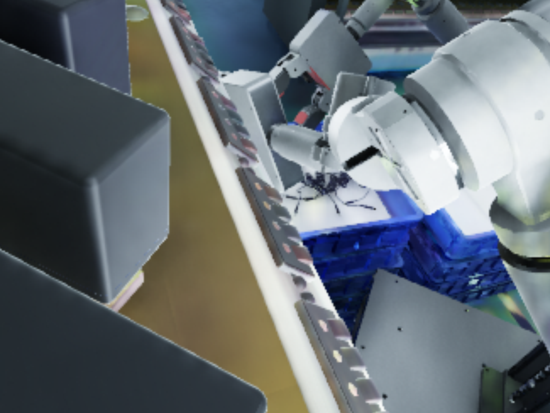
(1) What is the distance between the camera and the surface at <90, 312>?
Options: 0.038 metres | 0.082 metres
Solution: 0.082 metres
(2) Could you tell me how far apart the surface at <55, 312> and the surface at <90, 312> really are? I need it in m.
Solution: 0.006 metres
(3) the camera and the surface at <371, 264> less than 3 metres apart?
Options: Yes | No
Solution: Yes
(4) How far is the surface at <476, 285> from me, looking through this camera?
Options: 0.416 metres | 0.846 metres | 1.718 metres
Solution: 1.718 metres
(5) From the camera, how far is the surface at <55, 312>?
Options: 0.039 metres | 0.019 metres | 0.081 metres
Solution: 0.081 metres
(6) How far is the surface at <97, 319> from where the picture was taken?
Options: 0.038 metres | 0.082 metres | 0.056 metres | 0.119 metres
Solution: 0.082 metres
